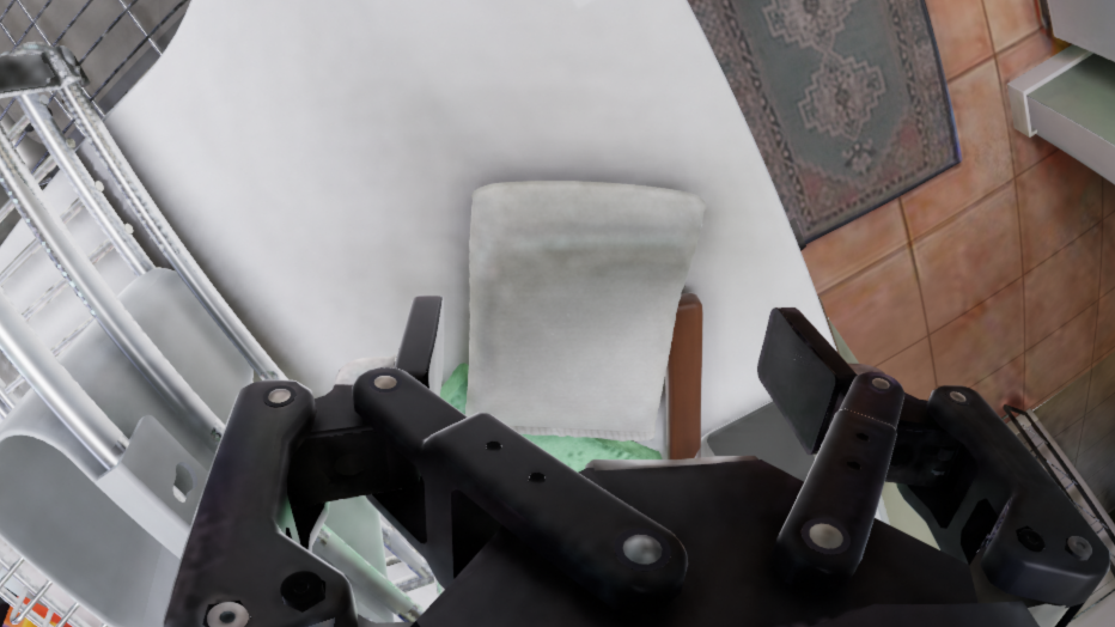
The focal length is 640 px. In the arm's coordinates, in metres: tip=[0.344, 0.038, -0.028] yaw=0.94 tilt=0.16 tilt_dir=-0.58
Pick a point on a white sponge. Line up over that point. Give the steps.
White sponge: at (556, 251)
Going straight down, the gripper lands at: (585, 253)
Gap right in the image ≈ -0.009 m
Gap up in the image ≈ 0.001 m
Image right, in the arm's axes = (cos(yaw), sin(yaw)) = (cos(0.94), sin(0.94)) = (0.590, 0.808)
Image up, in the arm's axes = (-sin(yaw), cos(yaw)) = (-0.808, 0.590)
Move = gap right * image right + gap up * image up = -0.009 * (0.590, 0.808) + 0.001 * (-0.808, 0.590) = (-0.006, -0.007) m
Target = tip + move = (0.344, 0.038) + (-0.006, -0.007) = (0.338, 0.031) m
Length of the move = sqrt((-0.006)^2 + (-0.007)^2) = 0.009 m
Lined up to begin with (within 0.02 m)? 0.009 < 0.02, so yes
